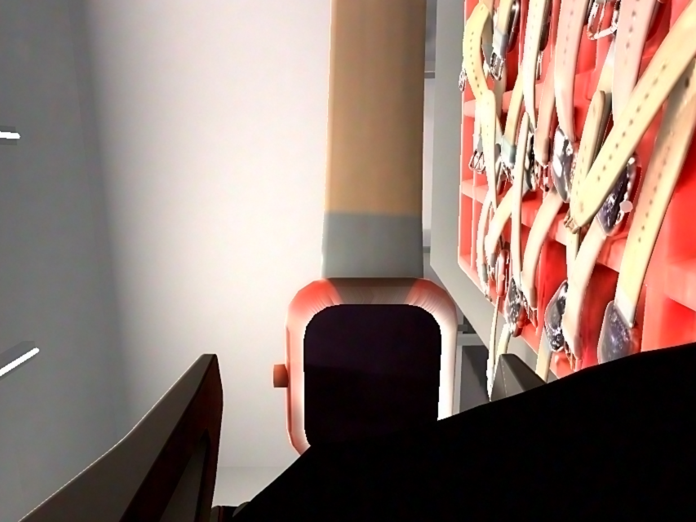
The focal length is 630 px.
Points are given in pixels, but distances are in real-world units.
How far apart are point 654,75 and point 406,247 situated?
17.6cm

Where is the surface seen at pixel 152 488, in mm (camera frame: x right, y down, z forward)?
(-27, 32, 88)

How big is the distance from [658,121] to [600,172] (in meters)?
0.043

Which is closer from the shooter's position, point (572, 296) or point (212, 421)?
point (212, 421)

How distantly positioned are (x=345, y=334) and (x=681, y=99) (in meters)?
0.192

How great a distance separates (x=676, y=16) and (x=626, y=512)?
0.942 feet

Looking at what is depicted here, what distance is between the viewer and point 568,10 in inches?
13.29

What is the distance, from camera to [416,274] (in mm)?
129

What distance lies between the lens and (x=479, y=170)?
1.789 ft

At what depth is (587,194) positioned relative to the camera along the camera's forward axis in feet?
0.973

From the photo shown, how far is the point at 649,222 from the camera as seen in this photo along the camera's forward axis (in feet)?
0.905

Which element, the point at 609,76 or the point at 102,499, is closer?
the point at 102,499

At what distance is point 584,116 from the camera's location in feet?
1.272

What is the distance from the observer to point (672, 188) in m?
0.258

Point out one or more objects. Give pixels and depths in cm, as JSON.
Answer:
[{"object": "cream watch", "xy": [681, 112], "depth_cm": 24.7}]

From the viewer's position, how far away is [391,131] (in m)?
0.134

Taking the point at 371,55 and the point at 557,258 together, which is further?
the point at 557,258

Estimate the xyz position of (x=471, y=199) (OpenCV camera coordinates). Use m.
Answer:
(0.138, -0.069, 0.713)
